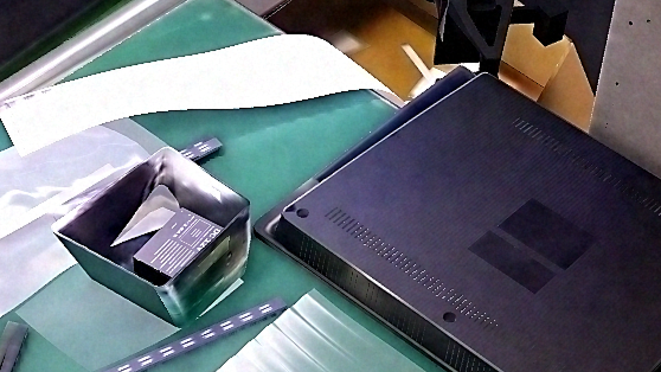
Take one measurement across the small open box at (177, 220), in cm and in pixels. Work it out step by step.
True span ≈ 13.5 cm
Edge pixels: (107, 287), (220, 180)
Span in the image = √((220 - 107)² + (287 - 180)²) = 156 px
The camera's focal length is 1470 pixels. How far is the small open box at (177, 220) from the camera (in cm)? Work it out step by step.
Depth = focal length × true span / span in the image = 1470 × 13.5 / 156 = 127.2 cm
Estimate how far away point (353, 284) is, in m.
1.26
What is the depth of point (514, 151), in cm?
138.2
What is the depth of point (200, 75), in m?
1.46
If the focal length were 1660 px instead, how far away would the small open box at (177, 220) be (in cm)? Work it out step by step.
Depth = focal length × true span / span in the image = 1660 × 13.5 / 156 = 143.7 cm
